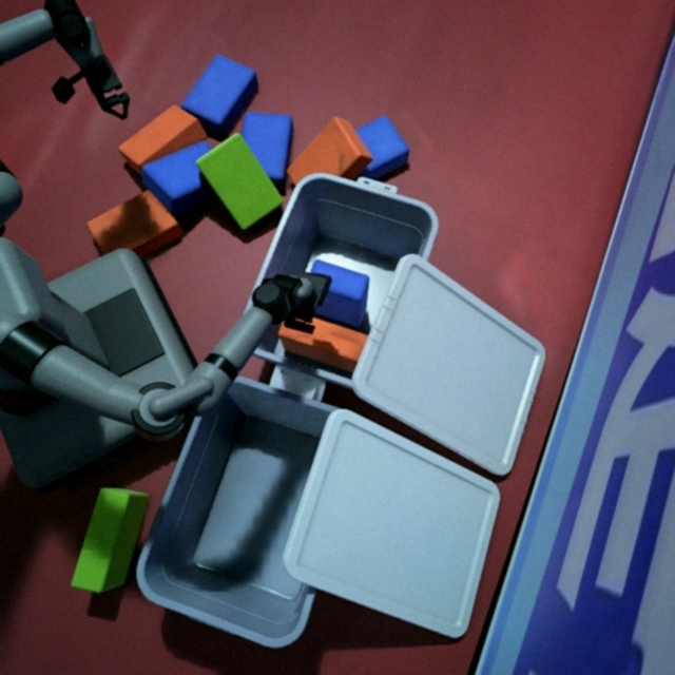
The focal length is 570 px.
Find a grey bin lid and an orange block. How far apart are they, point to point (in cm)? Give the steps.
Grey bin lid: pixel (418, 521), depth ≈ 132.7 cm
Orange block: pixel (134, 229), depth ≈ 163.9 cm
Difference in the image plane ≈ 107.5 cm
Depth difference = 163.9 - 132.7 = 31.2 cm
Straight-line distance = sqrt(difference in the image plane^2 + depth difference^2) = sqrt(107.5^2 + 31.2^2) = 111.9 cm
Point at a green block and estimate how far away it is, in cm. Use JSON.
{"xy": [123, 520], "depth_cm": 135.6}
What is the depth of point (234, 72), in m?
1.784
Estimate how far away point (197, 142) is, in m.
1.724
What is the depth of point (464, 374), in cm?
141.8
